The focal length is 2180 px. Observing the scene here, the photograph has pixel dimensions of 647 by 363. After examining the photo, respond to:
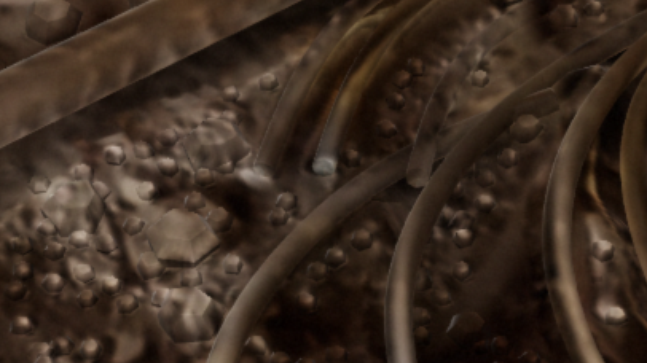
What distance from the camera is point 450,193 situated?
0.60 metres

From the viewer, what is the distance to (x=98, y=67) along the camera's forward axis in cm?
60.0

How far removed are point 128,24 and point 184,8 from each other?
18 millimetres

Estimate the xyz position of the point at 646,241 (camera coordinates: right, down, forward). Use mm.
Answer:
(85, 16, 577)

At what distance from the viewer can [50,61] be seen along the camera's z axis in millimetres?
595

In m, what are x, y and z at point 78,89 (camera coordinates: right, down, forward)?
(-0.067, -0.025, 0.597)

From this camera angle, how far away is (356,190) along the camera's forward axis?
60.0cm

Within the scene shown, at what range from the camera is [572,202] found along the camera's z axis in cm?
58.5

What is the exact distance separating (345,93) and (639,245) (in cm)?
9.9

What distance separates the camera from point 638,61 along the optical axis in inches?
24.27

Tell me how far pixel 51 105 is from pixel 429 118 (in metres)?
0.11

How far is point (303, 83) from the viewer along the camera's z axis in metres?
0.63

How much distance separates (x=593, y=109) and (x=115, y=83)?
0.13 meters

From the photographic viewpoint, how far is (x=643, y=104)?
2.002 ft

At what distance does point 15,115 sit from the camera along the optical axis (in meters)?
0.59

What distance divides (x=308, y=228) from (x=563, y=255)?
0.07m

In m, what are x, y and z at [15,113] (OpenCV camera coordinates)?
(-0.083, -0.018, 0.586)

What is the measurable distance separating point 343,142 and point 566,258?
0.257 ft
